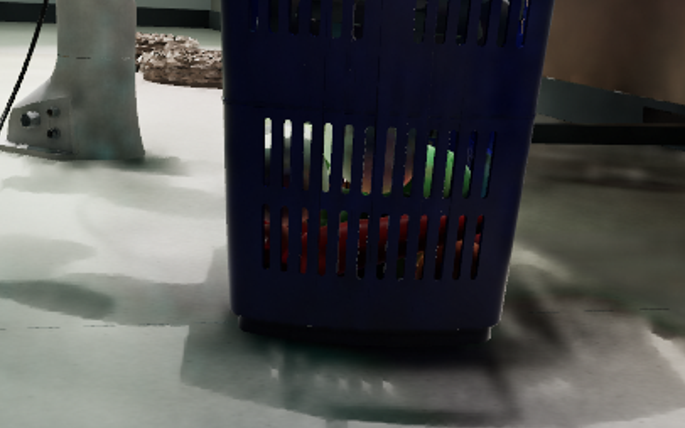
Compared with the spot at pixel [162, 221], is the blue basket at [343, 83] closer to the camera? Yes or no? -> yes
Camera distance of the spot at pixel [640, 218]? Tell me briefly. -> The spot at pixel [640, 218] sits about 1490 mm away.
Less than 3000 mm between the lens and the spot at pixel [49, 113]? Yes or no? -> yes
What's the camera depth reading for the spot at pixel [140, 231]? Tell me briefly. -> About 1266 mm.
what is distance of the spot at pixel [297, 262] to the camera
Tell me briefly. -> That's 894 mm.
